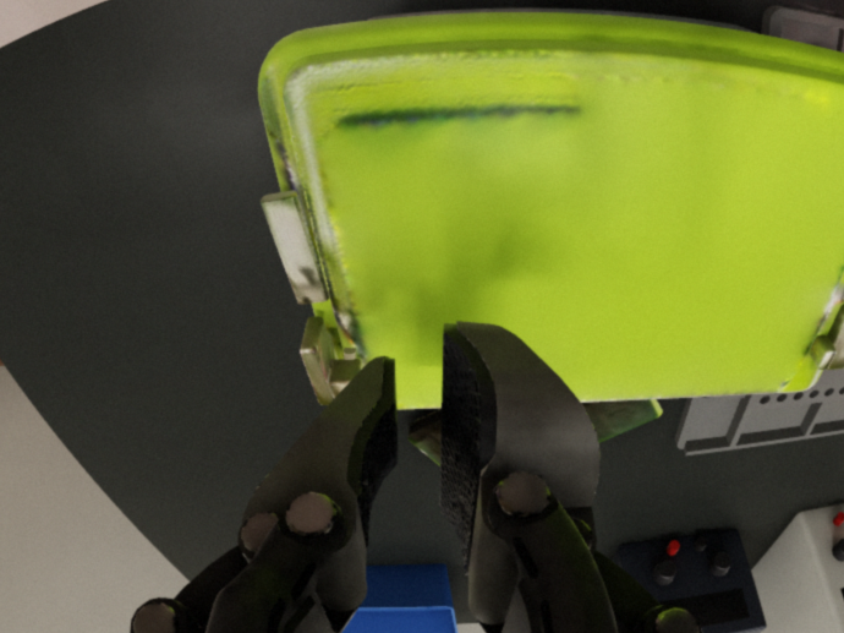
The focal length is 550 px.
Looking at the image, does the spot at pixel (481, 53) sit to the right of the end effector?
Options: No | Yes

Yes

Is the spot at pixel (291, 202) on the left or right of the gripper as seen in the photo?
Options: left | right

left

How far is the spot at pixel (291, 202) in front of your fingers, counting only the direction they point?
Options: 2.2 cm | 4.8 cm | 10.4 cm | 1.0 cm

2.2 cm

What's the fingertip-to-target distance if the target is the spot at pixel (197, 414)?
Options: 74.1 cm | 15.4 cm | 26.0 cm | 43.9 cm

26.0 cm

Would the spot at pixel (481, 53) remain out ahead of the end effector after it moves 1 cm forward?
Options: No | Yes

Yes

